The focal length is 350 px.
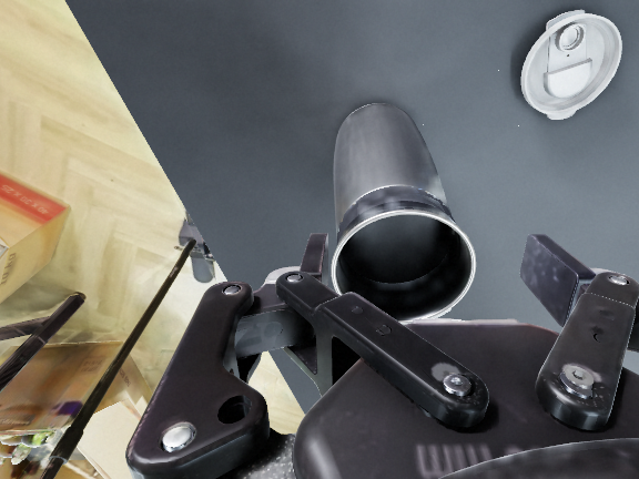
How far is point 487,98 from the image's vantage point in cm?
35.6

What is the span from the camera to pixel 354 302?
9.0 cm

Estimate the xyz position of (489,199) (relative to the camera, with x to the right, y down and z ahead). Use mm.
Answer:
(209, -50, 417)

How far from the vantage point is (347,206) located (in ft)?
0.734

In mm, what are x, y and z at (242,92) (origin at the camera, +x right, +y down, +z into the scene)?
(-79, -153, 376)

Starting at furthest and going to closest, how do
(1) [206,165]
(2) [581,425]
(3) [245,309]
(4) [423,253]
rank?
(1) [206,165] → (4) [423,253] → (3) [245,309] → (2) [581,425]

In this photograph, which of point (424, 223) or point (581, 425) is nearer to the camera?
point (581, 425)

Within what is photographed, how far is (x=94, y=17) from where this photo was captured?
1.155ft

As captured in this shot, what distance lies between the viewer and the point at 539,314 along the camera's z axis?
51.1 cm

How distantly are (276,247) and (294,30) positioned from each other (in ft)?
0.838

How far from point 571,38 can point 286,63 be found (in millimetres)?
270

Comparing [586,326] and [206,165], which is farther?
[206,165]

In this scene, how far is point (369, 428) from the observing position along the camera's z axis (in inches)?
2.55

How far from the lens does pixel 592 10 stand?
1.009 feet

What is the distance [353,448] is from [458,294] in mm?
166

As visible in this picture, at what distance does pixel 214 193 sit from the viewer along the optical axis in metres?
0.444

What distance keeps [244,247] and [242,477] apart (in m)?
0.429

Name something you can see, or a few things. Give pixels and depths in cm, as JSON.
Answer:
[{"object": "silver flask", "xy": [426, 278], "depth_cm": 24.2}, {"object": "flask lid", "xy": [576, 79], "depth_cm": 32.5}]
